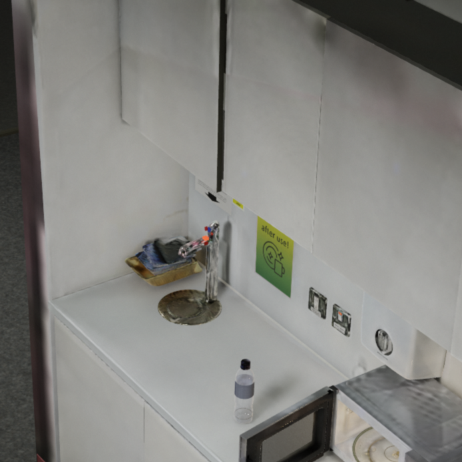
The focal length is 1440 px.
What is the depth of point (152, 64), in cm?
458.6
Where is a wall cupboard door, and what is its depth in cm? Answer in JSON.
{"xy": [368, 192], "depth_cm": 385.1}
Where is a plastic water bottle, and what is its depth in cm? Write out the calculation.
Location: (245, 411)
Endpoints: (234, 395), (253, 396)
Apparent size = √((253 − 234)² + (396 − 395)²) = 19 px
True size ≈ 5.9 cm
Depth = focal length × true size ÷ apparent size = 1440 × 5.9 ÷ 19 = 447.2 cm
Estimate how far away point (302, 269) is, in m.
4.758
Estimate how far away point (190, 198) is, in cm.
522.2
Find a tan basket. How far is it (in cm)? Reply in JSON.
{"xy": [195, 267], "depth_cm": 517.9}
